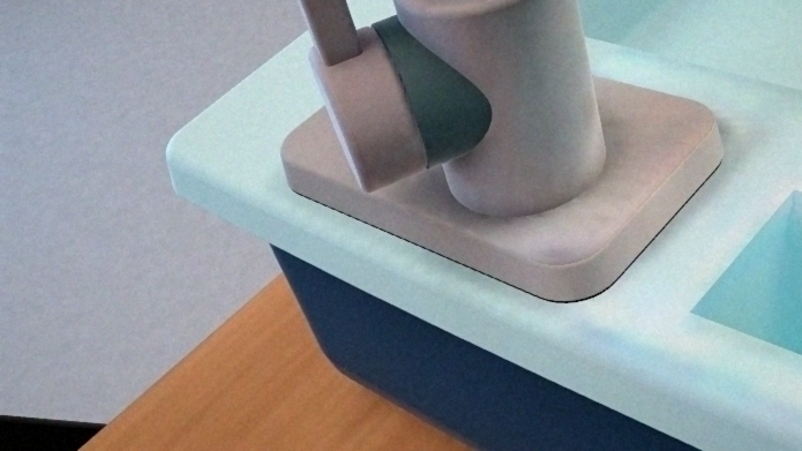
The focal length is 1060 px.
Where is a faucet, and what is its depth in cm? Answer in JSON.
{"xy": [616, 217], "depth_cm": 17.1}
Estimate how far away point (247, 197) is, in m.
0.217
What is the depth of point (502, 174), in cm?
17.2
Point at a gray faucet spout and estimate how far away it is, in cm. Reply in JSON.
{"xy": [480, 65], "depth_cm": 15.9}
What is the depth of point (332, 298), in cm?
23.7
